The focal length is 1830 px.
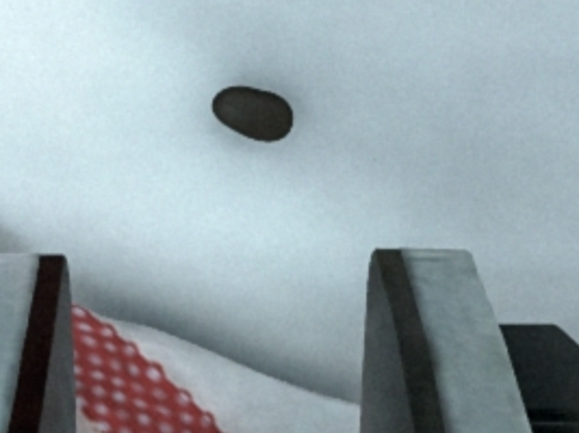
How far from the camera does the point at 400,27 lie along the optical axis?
18.7 centimetres

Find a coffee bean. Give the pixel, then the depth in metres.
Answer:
(265,113), 0.187 metres

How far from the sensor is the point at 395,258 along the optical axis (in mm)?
118

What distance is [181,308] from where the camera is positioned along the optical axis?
0.199 metres

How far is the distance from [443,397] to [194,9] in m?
0.091

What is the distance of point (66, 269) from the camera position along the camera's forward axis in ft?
0.393

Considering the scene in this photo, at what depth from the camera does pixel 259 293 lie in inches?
7.82

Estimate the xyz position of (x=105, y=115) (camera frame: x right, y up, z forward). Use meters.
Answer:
(-0.019, 0.010, 0.190)

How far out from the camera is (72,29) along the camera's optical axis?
18.6 centimetres

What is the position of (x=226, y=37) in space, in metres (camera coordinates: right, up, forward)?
(-0.006, 0.018, 0.187)

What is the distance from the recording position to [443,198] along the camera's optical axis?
0.195m

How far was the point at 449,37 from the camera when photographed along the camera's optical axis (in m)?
0.188
